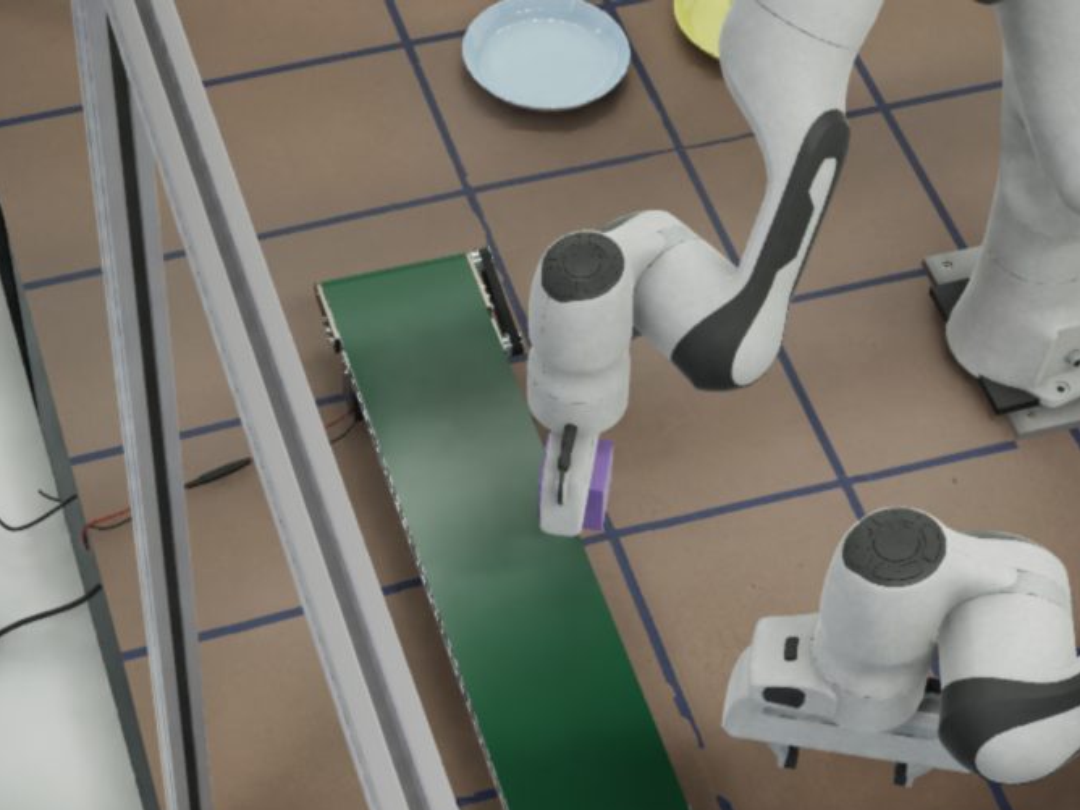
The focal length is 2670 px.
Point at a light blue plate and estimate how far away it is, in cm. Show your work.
Location: (544, 36)
Opposite edges: (462, 55), (630, 55)
Size in the image = 630 - 462 = 168 px
Physical size ~ 18.5 cm
Depth = focal length * physical size / size in the image = 2670 * 18.5 / 168 = 294.0 cm
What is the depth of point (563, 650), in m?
2.381
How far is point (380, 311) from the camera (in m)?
2.625
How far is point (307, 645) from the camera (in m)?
2.458
